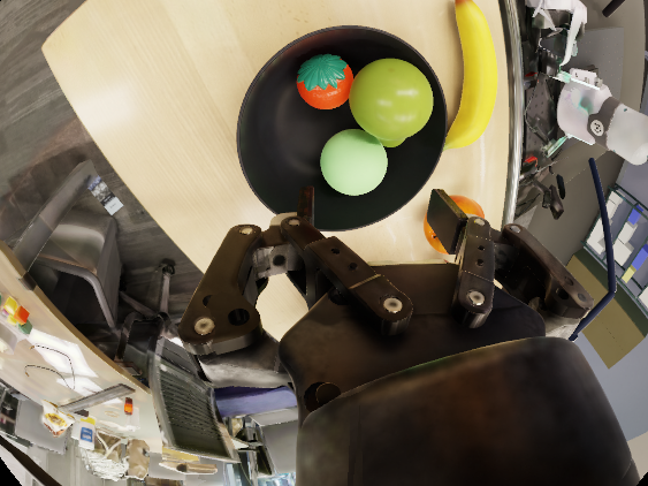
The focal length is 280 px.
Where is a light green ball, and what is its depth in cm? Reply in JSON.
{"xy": [347, 172], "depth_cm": 22.0}
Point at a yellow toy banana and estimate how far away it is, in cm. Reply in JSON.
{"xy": [464, 123], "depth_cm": 25.8}
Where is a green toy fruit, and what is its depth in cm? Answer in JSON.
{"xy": [393, 107], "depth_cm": 17.1}
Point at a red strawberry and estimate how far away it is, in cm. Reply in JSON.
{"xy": [333, 80], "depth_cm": 17.9}
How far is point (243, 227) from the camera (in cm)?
10.5
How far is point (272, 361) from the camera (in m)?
0.067
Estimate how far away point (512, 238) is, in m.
0.106
